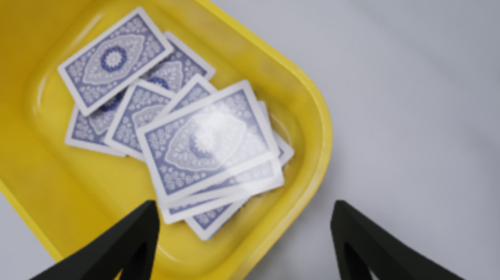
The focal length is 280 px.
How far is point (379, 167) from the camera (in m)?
0.186
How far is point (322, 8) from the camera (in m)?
0.209
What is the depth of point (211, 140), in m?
0.188
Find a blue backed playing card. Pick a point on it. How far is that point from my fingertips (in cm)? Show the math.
Where the fingertips would meet: pixel (245, 212), depth ≈ 10.7 cm
Blue backed playing card: pixel (210, 146), depth ≈ 18.8 cm
Ahead = object depth - fingertip depth = 18.8 - 10.7 = 8.1 cm
Right of the fingertips ≈ -2.3 cm
Down from the fingertips ≈ -2.4 cm
Straight-line distance = √(ahead² + right² + down²) = √(8.1² + (-2.3)² + (-2.4)²) = 8.8 cm
